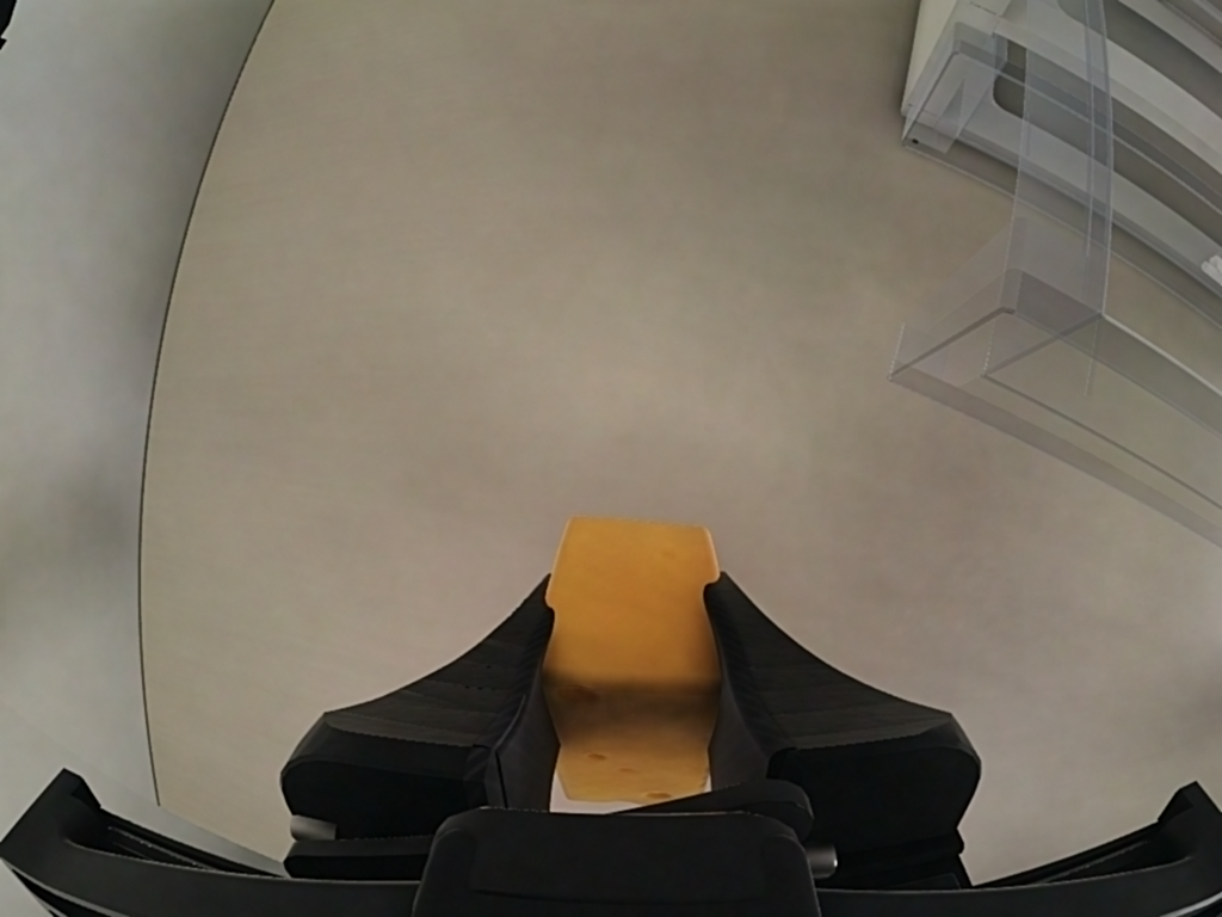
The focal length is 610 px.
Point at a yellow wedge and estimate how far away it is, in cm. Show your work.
Location: (619, 690)
Edge pixels: (545, 657), (719, 665)
Apparent span = √((719 − 545)² + (665 − 657)²) = 174 px
Physical span ≈ 2.7 cm
Distance = focal length × physical span / apparent span = 610 × 2.7 / 174 = 9.5 cm
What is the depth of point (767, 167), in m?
0.24
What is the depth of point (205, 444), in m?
0.26
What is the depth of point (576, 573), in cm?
11.1
